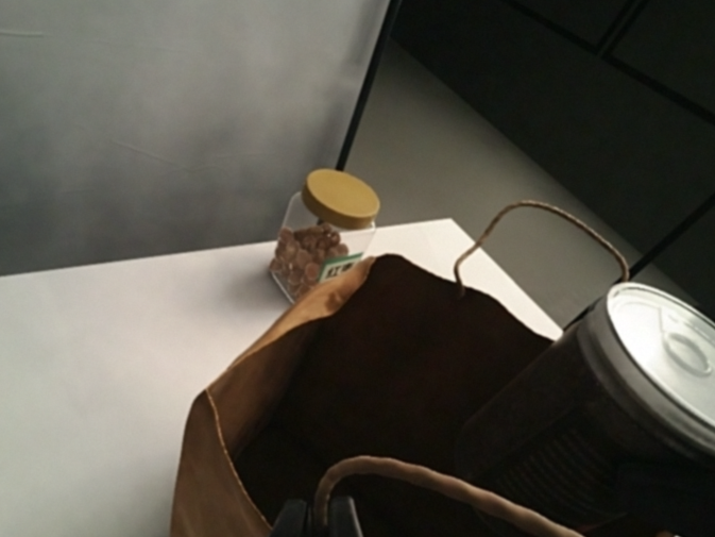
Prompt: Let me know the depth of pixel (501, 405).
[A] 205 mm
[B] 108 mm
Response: A

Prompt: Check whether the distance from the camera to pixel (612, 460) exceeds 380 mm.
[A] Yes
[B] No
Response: B

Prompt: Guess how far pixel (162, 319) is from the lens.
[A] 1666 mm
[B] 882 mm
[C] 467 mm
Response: C

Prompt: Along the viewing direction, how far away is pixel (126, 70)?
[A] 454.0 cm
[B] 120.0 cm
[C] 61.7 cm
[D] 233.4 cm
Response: C

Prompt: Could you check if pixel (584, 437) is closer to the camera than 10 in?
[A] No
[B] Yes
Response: B

